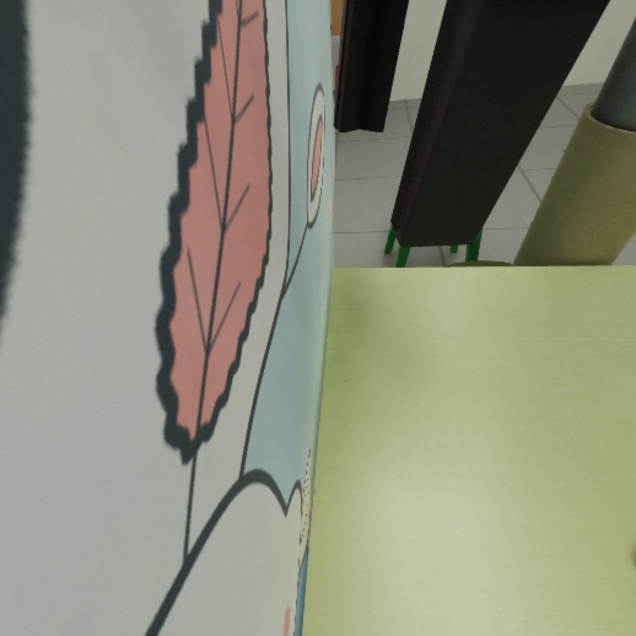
Q: Distance between the surface at (626, 210) and the surface at (483, 349) please
(Unit: inches) Return JSON.
A: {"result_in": 12.6}
Q: Given the surface at (429, 251) and the surface at (626, 210), return the one farther from the camera. Return JSON.
A: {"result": "surface at (429, 251)"}
Q: I want to know how far the surface at (558, 324) is from the surface at (429, 251). (Unit: inches) Return JSON.
A: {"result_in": 50.4}
Q: For the surface at (483, 349) and the surface at (538, 582), whose distance to the camera is larger? Return JSON.
A: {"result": "surface at (483, 349)"}
